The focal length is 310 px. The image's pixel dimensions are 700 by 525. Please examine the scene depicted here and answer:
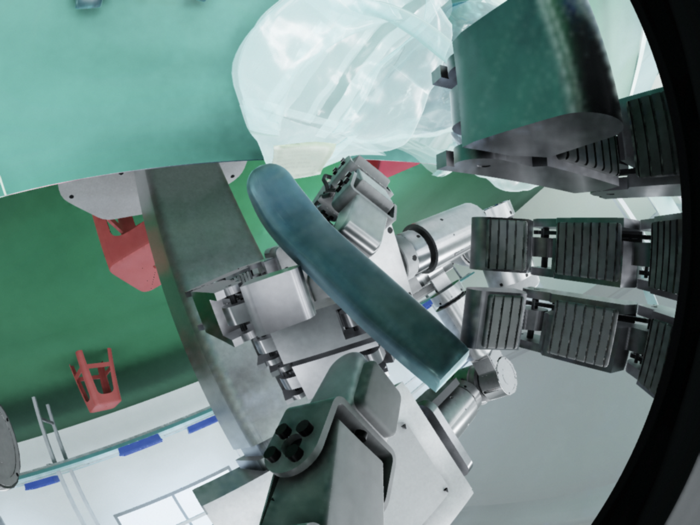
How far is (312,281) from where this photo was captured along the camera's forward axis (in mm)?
220

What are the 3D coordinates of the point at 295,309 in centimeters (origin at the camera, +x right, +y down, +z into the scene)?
(-2.3, 2.0, 13.0)

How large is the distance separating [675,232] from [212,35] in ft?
0.93

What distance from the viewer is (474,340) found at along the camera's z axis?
0.11 metres

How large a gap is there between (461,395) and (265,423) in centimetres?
37.9

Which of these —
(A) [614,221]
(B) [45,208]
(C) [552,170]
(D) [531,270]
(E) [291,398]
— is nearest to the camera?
(C) [552,170]

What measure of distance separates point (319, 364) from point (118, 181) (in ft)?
2.38

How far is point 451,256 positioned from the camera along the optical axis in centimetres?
29.0

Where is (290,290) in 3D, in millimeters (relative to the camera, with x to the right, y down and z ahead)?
(-25, 12, 129)

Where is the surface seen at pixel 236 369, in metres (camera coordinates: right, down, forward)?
(-0.132, 0.125, 0.333)

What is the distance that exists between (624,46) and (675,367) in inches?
44.86

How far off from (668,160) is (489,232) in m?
0.08

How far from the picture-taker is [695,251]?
26 millimetres

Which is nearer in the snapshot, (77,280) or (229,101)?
(229,101)

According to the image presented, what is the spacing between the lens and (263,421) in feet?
1.03

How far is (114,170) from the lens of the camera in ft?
0.73

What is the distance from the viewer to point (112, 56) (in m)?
0.14

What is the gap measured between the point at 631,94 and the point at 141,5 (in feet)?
6.52

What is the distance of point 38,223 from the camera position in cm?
82.3

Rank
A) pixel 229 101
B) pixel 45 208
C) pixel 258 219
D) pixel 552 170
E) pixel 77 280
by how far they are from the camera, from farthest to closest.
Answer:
pixel 258 219 → pixel 77 280 → pixel 45 208 → pixel 229 101 → pixel 552 170

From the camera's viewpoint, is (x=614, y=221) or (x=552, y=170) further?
(x=614, y=221)

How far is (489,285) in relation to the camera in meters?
0.36
